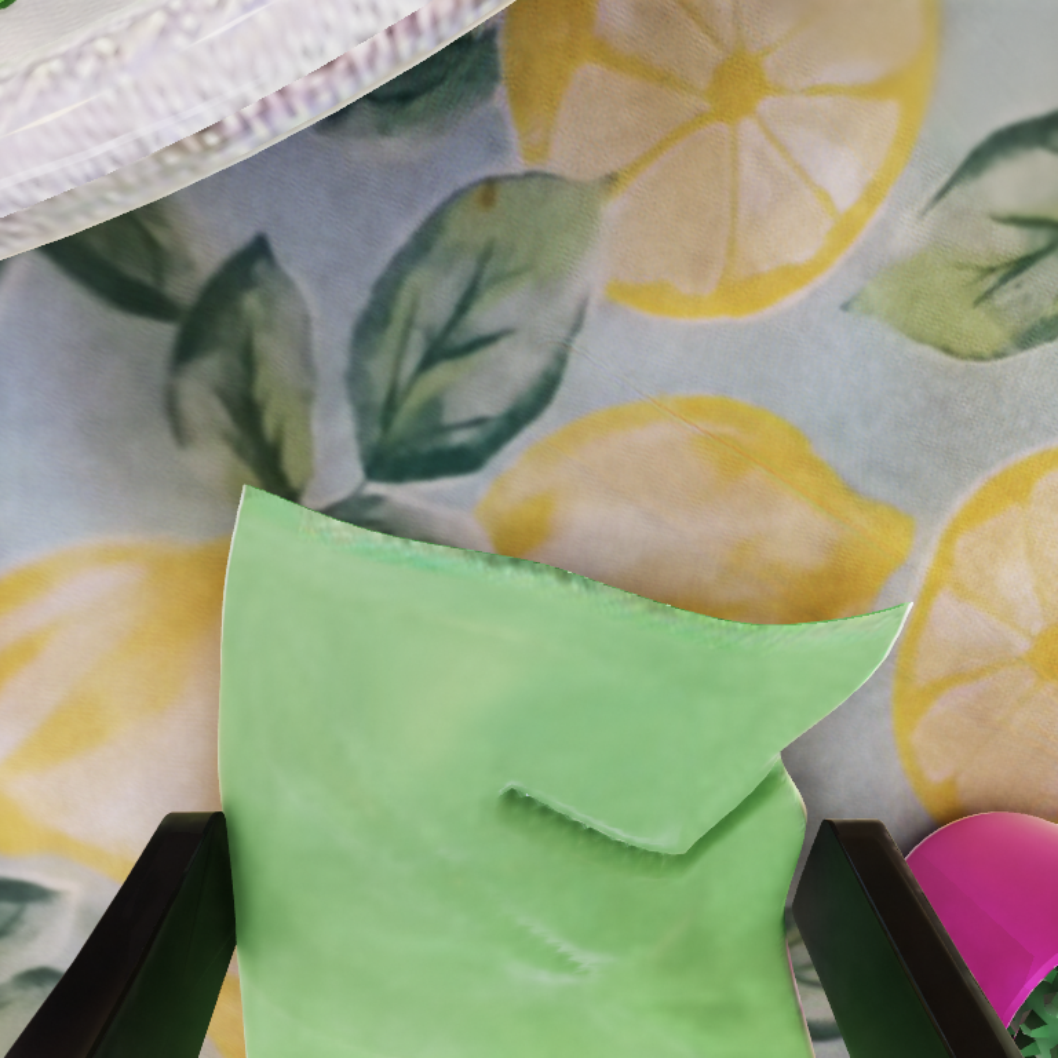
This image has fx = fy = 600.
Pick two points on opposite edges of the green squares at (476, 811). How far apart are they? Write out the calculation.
Real span ≈ 7.6 cm
Edge pixels: (217, 766), (794, 867)
Span in pixels = √((794 − 217)² + (867 − 766)²) = 586 px
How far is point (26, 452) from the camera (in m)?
0.096
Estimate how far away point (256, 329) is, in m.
0.104
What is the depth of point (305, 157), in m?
0.100
